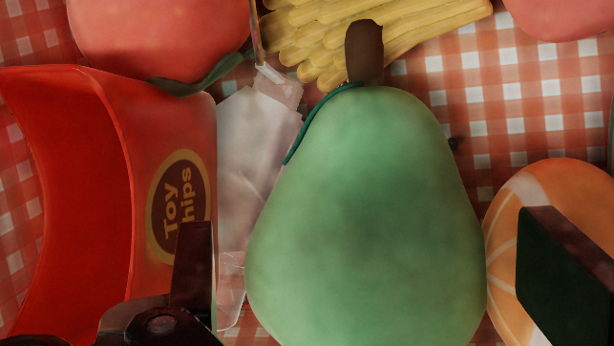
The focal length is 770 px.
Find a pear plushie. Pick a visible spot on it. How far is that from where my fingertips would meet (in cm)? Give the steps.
Where the fingertips would meet: at (360, 243), depth ≈ 16.9 cm
Pear plushie: at (353, 291), depth ≈ 18.8 cm
Forward = object depth - fingertip depth = 18.8 - 16.9 = 1.9 cm
Right of the fingertips ≈ 0.2 cm
Down from the fingertips ≈ 1.6 cm
Straight-line distance = sqrt(forward^2 + right^2 + down^2) = sqrt(1.9^2 + 0.2^2 + 1.6^2) = 2.5 cm
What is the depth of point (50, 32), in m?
0.215
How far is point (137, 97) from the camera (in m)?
0.195
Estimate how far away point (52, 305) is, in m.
0.206
